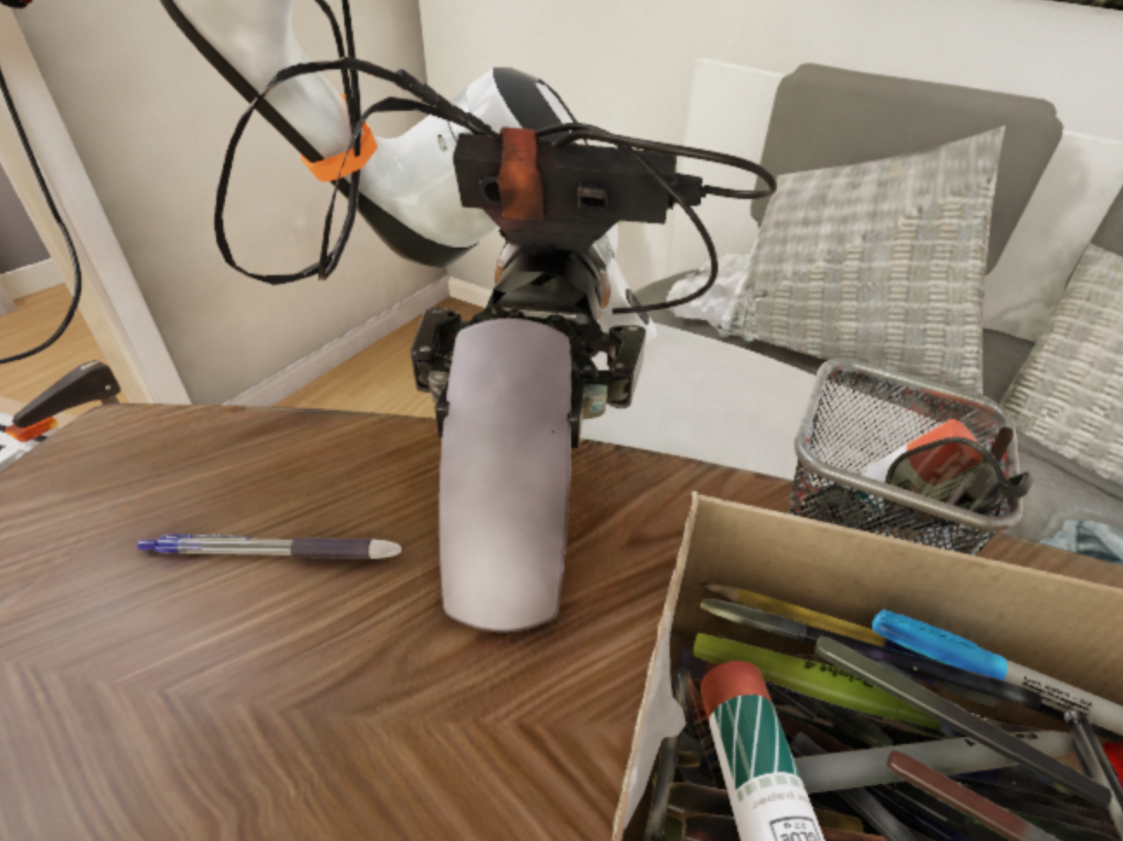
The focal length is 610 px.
how wide would u say the spectacle case seen at [525, 551] is
A rough figure will do. Answer: I'd say 7 cm.
What's the spatial distance between the pen seen at [317, 549] and the spectacle case seen at [525, 551]? A rough figure will do. Answer: Estimated: 12 cm.
which one closer to camera, the glue stick seen at [772, 828] or the spectacle case seen at [525, 551]? Answer: The closer one is the glue stick.
please estimate depth for the cushion seen at [1106, 404]
A rough figure will do. Answer: 120 cm from the camera.
How long does the spectacle case seen at [525, 551] measure from end to end? A rough figure will do. Answer: Approximately 16 cm.
